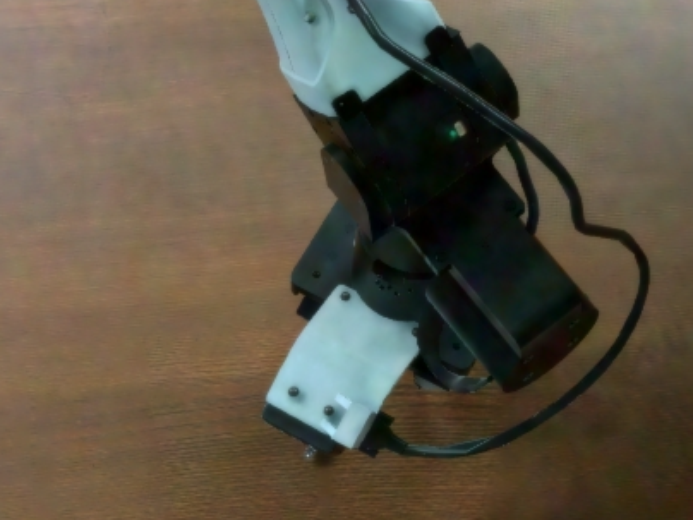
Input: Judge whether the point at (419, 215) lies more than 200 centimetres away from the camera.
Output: no
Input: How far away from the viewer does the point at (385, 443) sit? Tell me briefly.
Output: Around 106.7 centimetres.
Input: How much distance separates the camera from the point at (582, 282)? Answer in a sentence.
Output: It's 120.7 centimetres away.
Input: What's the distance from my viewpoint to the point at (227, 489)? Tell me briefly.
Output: About 118.0 centimetres from the camera.
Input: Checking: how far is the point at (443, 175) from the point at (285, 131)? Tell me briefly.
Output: Somewhere around 31.3 centimetres.
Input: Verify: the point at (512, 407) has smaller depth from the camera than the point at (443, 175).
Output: no
